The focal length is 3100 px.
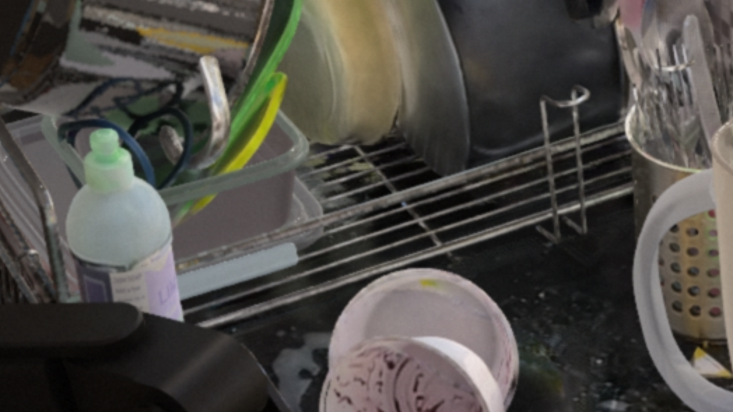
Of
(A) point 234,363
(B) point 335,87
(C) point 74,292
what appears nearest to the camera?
(A) point 234,363

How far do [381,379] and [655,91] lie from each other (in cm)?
27.0

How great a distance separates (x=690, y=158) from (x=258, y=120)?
0.28 metres

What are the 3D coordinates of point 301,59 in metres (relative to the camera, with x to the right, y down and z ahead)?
(-0.045, -0.101, 2.124)

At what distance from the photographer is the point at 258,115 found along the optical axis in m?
2.03

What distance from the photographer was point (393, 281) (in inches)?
76.30

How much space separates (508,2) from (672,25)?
0.11 m

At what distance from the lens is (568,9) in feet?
6.49

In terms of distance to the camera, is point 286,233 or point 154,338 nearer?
point 154,338

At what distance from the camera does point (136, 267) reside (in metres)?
1.79

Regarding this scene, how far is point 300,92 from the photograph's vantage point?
7.055 feet

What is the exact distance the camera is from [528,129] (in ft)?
6.65

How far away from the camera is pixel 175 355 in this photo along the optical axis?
1713 mm

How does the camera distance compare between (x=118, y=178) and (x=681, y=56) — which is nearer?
(x=118, y=178)

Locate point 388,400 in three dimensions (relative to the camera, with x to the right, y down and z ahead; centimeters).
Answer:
(1.4, 12.2, 193.6)

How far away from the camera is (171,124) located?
6.562ft

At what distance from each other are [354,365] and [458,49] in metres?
0.22

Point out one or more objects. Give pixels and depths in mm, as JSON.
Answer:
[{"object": "wire dish rack", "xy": [523, 221], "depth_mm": 2064}, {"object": "fork", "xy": [686, 119], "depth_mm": 1995}]
